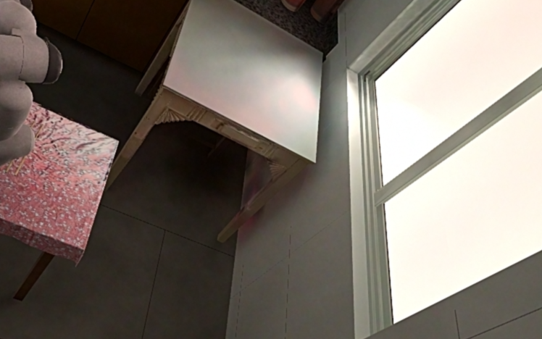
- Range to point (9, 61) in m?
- The depth of point (9, 61) is 1.41 m.
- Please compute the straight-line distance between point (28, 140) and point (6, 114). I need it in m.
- Between point (28, 140) and point (6, 114), the distance is 0.25 m.
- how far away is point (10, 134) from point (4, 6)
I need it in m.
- Point (10, 134) lies at a distance from point (4, 6) of about 0.33 m.
